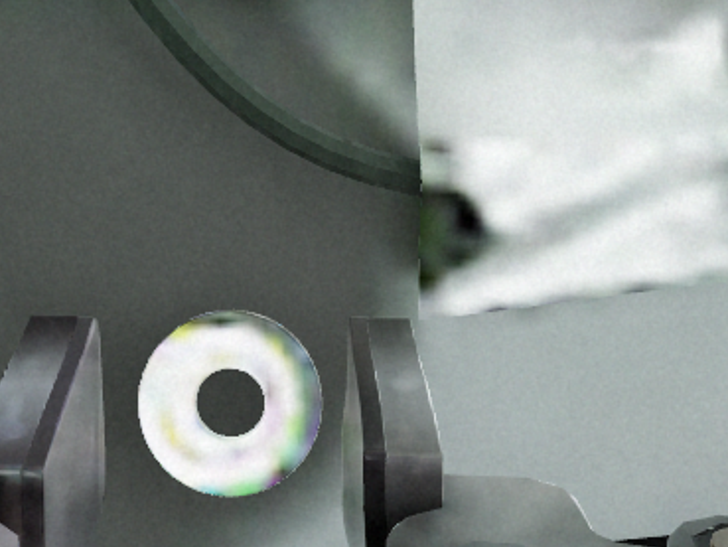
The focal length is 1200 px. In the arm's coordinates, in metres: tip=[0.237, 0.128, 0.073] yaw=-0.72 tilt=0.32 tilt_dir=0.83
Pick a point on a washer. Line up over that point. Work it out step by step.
Washer: pixel (291, 368)
Where the gripper would land: (233, 374)
Gap right in the image ≈ 0.007 m
Gap up in the image ≈ 0.001 m
Image right, in the arm's axes = (cos(yaw), sin(yaw)) = (cos(-0.72), sin(-0.72)) = (0.752, -0.659)
Image up, in the arm's axes = (-sin(yaw), cos(yaw)) = (0.659, 0.752)
Move = gap right * image right + gap up * image up = 0.007 * (0.752, -0.659) + 0.001 * (0.659, 0.752) = (0.006, -0.004) m
Target = tip + move = (0.237, 0.128) + (0.006, -0.004) = (0.243, 0.124) m
Length of the move = sqrt(0.006^2 + (-0.004)^2) = 0.007 m
Lined up already (within 0.02 m)? 0.007 < 0.02, so yes
